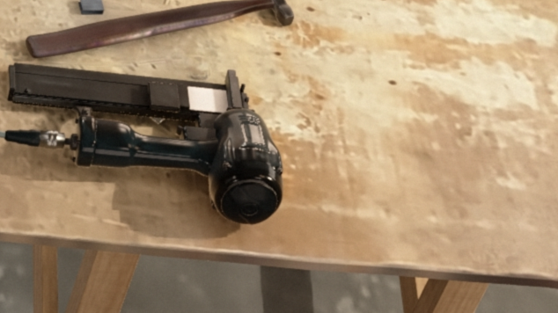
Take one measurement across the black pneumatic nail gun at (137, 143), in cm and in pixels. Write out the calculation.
True size ≈ 36.9 cm
Edges: (4, 139), (277, 148)
Size in pixels = √((277 − 4)² + (148 − 139)²) = 273 px
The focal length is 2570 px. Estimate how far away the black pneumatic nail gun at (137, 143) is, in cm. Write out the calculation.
Depth = focal length × true size / size in pixels = 2570 × 36.9 / 273 = 347.4 cm
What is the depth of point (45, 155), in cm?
350.8
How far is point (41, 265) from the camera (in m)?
4.052
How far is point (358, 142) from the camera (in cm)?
366.4
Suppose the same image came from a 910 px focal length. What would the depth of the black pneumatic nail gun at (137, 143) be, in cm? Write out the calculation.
Depth = focal length × true size / size in pixels = 910 × 36.9 / 273 = 123.0 cm
